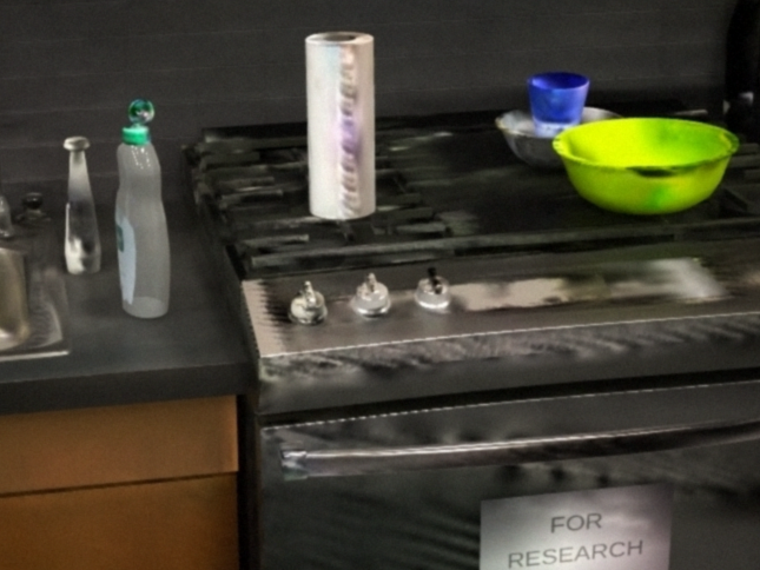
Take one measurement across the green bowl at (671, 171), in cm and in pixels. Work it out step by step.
Actual span ≈ 18.6 cm
Edges: (564, 166), (726, 166)
Span in the image = 726 − 564 = 162 px
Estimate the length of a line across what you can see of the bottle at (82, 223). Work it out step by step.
Actual span ≈ 17.2 cm
Edges: (81, 138), (83, 274)
Span in the image = √((83 − 81)² + (274 − 138)²) = 136 px
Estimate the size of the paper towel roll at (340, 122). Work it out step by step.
Actual span ≈ 21.7 cm
Edges: (339, 31), (342, 218)
Span in the image = √((342 − 339)² + (218 − 31)²) = 187 px
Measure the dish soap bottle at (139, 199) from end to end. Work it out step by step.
Actual span ≈ 24.6 cm
Edges: (131, 104), (149, 317)
Span in the image = √((149 − 131)² + (317 − 104)²) = 214 px
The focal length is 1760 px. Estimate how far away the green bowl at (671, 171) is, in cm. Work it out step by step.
Distance from the camera = focal length × actual span / span in the image = 1760 × 18.6 / 162 = 202.1 cm
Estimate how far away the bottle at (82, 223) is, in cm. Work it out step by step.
Distance from the camera = focal length × actual span / span in the image = 1760 × 17.2 / 136 = 222.6 cm
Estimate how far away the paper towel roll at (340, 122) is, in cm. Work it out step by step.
Distance from the camera = focal length × actual span / span in the image = 1760 × 21.7 / 187 = 204.2 cm
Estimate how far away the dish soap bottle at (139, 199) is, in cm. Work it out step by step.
Distance from the camera = focal length × actual span / span in the image = 1760 × 24.6 / 214 = 202.3 cm
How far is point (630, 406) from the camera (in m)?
1.970
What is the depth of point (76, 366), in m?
1.908
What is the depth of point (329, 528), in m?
1.944
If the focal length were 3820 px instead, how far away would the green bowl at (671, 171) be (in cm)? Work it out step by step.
Distance from the camera = focal length × actual span / span in the image = 3820 × 18.6 / 162 = 438.6 cm
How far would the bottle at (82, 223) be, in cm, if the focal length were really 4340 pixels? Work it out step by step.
Distance from the camera = focal length × actual span / span in the image = 4340 × 17.2 / 136 = 548.9 cm
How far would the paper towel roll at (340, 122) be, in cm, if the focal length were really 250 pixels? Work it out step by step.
Distance from the camera = focal length × actual span / span in the image = 250 × 21.7 / 187 = 29.0 cm
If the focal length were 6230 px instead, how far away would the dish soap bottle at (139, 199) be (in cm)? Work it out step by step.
Distance from the camera = focal length × actual span / span in the image = 6230 × 24.6 / 214 = 716.2 cm
